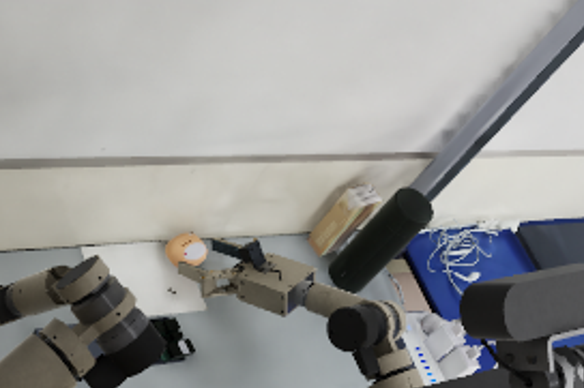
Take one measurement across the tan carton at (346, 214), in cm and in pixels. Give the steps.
Actual size ≈ 14.0 cm
Edge pixels: (315, 250), (372, 186)
Apparent size = √((372 - 315)² + (250 - 186)²) = 86 px
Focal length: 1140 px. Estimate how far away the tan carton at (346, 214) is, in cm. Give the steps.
Depth = focal length × actual size / apparent size = 1140 × 14.0 / 86 = 185.6 cm
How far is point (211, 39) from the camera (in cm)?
136.8
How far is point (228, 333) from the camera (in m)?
1.663
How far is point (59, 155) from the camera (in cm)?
146.2
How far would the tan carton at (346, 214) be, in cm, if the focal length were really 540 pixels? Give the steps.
Depth = focal length × actual size / apparent size = 540 × 14.0 / 86 = 87.9 cm
